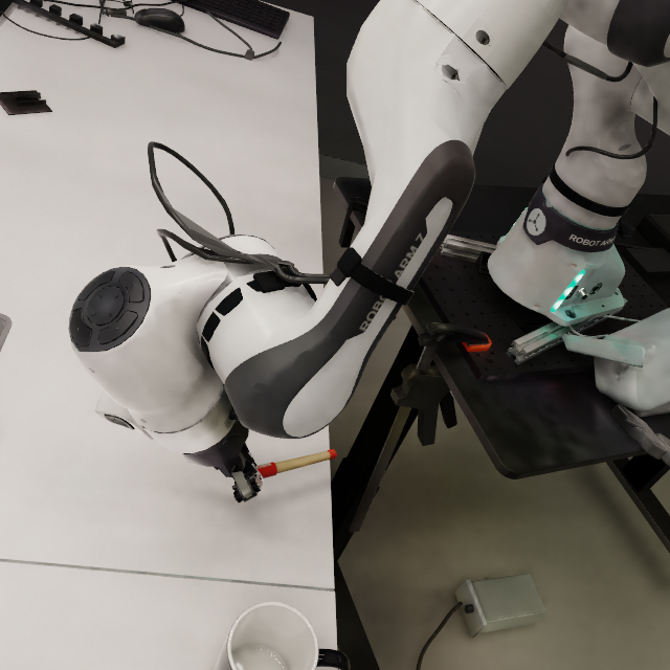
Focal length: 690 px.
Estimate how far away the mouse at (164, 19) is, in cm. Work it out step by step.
Real span ≈ 11.1 cm
Endpoints: (135, 13), (184, 23)
Span in pixels = √((184 − 135)² + (23 − 13)²) = 50 px
Distance from the camera = focal length × real span / span in pixels = 690 × 11.1 / 50 = 153.2 cm
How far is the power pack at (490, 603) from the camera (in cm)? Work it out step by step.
Real span ≈ 19.4 cm
Endpoints: (460, 610), (538, 592)
Span in pixels = √((538 − 460)² + (610 − 592)²) = 80 px
Distance from the camera = focal length × real span / span in pixels = 690 × 19.4 / 80 = 167.3 cm
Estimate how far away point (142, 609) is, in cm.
69.2
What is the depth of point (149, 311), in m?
0.492
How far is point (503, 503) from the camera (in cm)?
190.8
